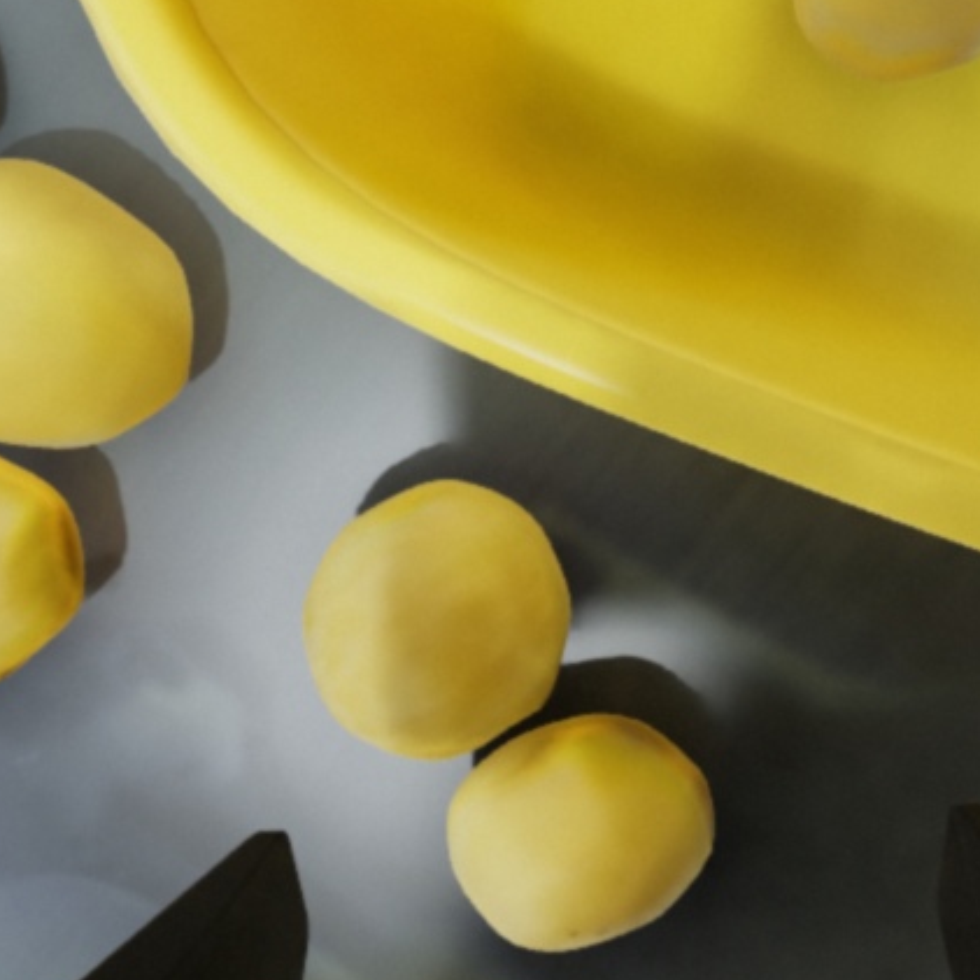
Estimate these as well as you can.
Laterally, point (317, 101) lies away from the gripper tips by 3 centimeters to the left.
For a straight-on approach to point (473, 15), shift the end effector 2 centimeters to the left and 7 centimeters up.
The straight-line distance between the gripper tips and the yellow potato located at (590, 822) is 7 centimeters.
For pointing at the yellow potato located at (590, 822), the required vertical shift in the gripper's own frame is down.
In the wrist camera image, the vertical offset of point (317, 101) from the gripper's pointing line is 7 centimeters up.
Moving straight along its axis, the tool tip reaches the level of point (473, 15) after 10 centimeters.
